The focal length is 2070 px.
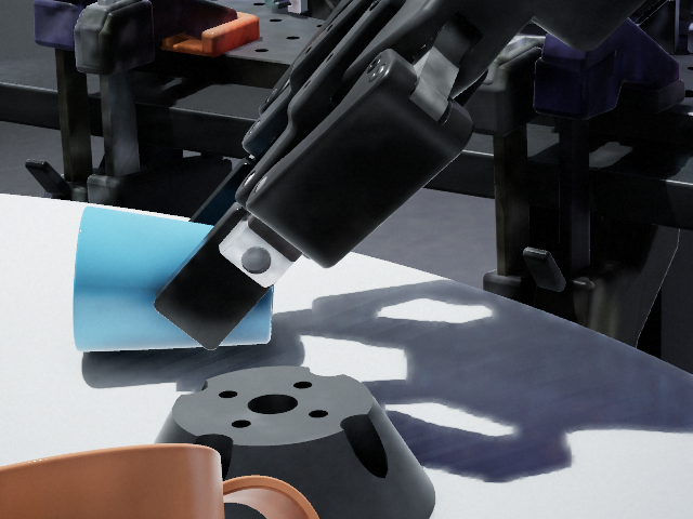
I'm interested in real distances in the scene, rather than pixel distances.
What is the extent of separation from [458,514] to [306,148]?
0.318 ft

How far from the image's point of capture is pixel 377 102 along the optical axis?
1.622ft

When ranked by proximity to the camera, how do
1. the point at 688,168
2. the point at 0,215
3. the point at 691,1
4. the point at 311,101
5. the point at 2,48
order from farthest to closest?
the point at 2,48 > the point at 691,1 > the point at 688,168 > the point at 0,215 > the point at 311,101

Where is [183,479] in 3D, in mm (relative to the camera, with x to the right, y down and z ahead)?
(-26, 35, 333)

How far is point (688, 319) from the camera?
1.090 meters

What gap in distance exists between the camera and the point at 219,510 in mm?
344

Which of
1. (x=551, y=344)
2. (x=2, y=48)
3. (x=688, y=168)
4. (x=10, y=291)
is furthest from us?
(x=2, y=48)

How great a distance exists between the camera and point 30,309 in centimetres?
62.4

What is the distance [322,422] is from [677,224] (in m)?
0.310

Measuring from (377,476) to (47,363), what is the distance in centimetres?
13.8

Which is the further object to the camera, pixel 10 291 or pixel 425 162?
pixel 10 291

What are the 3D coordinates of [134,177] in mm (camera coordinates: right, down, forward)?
(-88, -34, 863)

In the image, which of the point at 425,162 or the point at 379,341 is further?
the point at 379,341

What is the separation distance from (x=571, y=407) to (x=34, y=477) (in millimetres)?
241

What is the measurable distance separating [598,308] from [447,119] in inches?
10.78

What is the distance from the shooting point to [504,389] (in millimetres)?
550

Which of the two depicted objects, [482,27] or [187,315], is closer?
[482,27]

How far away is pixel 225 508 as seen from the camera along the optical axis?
0.460 meters

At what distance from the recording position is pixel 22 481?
1.053 ft

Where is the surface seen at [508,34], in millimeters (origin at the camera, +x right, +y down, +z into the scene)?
(41, -57, 520)

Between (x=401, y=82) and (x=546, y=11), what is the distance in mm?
50

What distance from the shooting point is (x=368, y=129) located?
49.9 centimetres

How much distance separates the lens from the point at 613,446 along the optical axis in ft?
1.685
